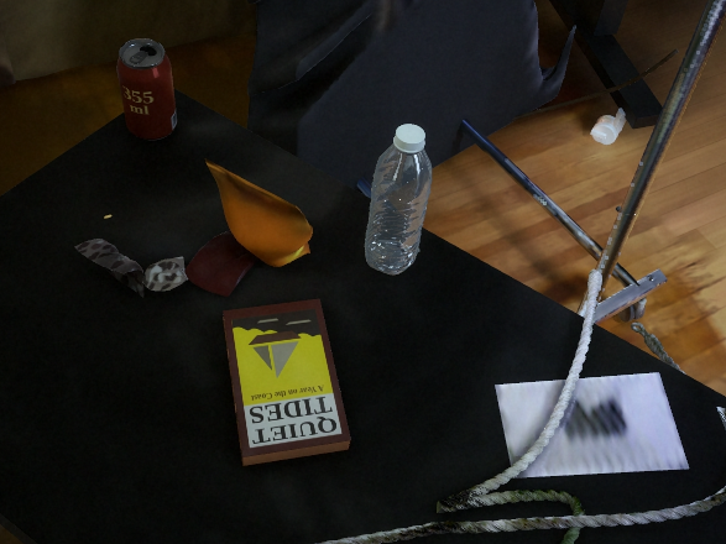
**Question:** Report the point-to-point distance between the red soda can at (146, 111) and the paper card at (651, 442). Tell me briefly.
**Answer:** That's roughly 703 millimeters.

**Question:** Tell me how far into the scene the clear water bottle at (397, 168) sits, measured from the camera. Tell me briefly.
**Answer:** 917 millimeters or so.

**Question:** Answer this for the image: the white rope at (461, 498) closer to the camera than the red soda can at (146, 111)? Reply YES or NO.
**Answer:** YES

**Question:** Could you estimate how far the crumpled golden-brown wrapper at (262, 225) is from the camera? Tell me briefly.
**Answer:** 979 millimeters.

